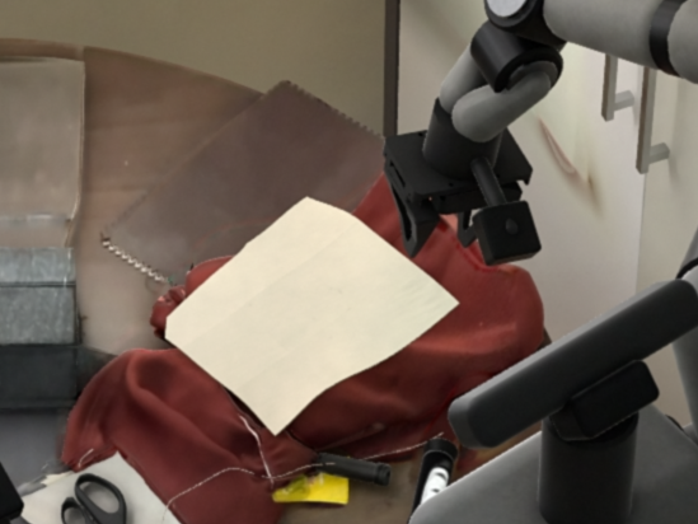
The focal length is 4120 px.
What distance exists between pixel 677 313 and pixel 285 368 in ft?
2.46

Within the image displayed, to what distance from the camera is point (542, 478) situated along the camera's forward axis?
8.481 feet

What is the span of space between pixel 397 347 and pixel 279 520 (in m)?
0.17

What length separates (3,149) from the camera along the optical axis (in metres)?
3.47

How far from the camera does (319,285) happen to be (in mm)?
3296

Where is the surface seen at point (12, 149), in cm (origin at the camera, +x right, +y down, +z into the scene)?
(-28.4, -9.5, 347.2)

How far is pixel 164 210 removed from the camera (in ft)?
11.30

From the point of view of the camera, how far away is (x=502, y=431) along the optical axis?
248.7 cm

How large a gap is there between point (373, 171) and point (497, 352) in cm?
23.7

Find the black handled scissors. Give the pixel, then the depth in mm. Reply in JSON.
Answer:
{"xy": [118, 518], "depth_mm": 3193}

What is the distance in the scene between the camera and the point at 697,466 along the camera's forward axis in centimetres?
264.0

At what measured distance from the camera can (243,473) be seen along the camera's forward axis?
3.22 meters

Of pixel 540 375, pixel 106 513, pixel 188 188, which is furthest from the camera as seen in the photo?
pixel 188 188

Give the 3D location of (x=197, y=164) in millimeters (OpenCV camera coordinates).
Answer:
(-128, -82, 3478)

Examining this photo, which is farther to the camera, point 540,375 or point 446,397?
point 446,397

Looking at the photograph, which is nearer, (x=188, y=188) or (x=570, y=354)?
(x=570, y=354)

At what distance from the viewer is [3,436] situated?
3.28 meters

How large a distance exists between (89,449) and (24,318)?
0.12 metres
